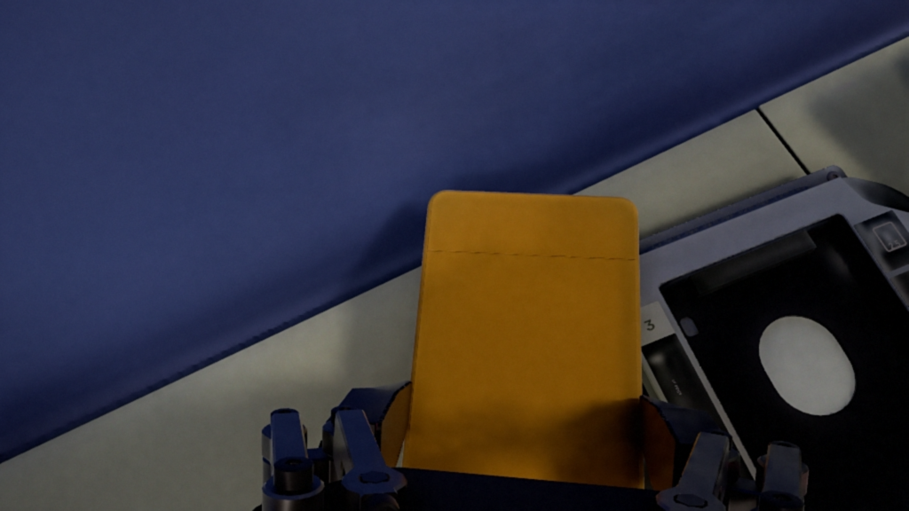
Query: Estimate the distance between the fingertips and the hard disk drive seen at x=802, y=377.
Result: 101 mm
